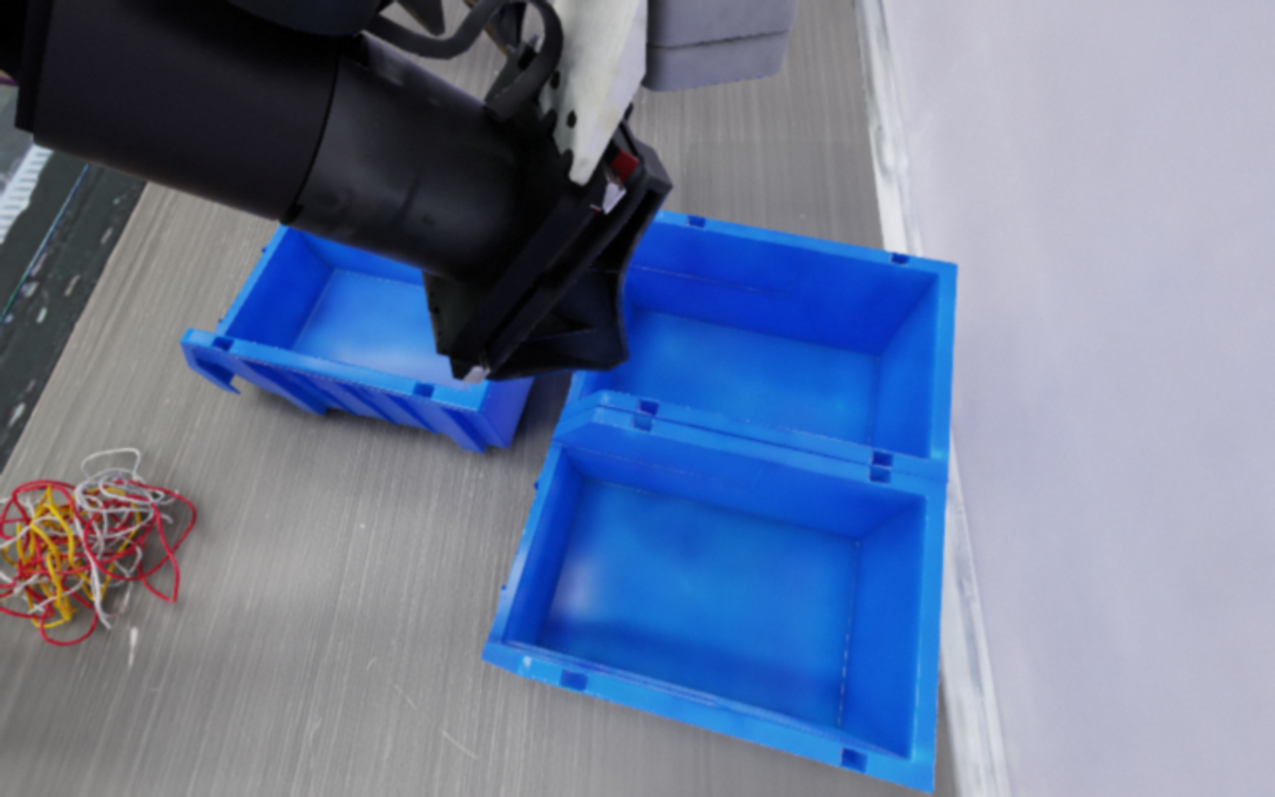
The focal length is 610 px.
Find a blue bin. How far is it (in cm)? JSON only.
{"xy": [698, 616], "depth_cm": 41.4}
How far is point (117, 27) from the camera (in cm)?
11.9
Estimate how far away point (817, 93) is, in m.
0.62
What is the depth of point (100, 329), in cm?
52.0
